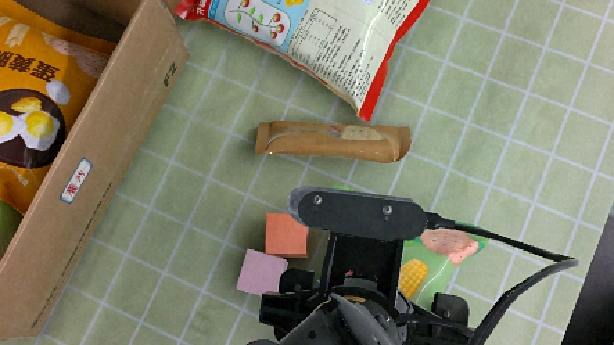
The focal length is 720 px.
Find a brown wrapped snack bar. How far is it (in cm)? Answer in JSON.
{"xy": [369, 148], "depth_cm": 62.5}
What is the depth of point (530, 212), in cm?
64.0
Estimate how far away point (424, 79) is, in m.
0.680
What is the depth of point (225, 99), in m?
0.694
